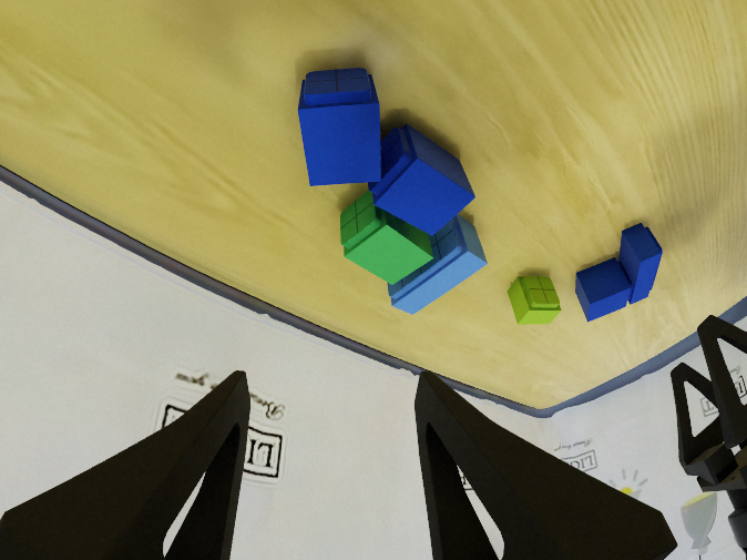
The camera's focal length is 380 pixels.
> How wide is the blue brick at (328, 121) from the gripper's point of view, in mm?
Just about 32mm.
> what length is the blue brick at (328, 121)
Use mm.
I make the blue brick at (328, 121) about 51mm.
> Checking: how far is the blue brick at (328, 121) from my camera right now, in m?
Estimated at 0.144m.
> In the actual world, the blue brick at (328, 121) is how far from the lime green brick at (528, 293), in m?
Around 0.202m.
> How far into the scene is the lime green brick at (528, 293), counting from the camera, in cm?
25.1cm or so.
